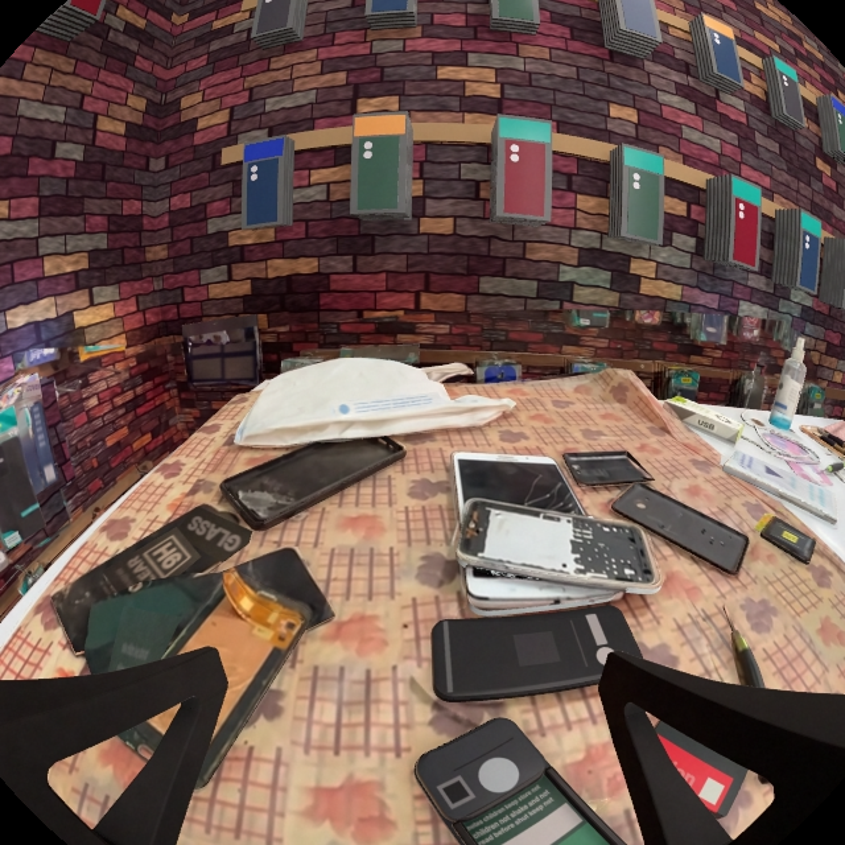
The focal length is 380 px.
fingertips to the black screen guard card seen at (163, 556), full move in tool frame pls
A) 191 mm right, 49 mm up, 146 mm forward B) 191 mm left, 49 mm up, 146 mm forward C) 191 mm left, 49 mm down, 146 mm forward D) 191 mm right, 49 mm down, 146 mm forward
C)
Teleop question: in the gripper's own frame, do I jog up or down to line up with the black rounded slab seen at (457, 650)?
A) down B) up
A)
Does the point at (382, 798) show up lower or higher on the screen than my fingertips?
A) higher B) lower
B)
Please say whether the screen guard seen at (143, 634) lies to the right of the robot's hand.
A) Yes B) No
B)
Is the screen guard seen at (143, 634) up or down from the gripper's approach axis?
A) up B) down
B)
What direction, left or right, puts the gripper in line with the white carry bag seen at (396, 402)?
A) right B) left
B)
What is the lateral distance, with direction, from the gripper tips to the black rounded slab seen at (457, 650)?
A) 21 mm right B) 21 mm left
A)
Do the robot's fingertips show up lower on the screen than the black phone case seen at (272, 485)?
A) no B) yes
B)
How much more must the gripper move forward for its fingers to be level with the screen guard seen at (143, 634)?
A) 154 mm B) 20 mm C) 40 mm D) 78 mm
D)
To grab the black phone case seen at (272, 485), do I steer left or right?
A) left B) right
A)
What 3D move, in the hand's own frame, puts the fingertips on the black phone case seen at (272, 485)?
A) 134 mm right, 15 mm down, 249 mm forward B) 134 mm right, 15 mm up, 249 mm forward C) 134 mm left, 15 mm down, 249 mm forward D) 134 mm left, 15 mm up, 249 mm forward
C)
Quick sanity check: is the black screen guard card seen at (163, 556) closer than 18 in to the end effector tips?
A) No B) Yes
B)
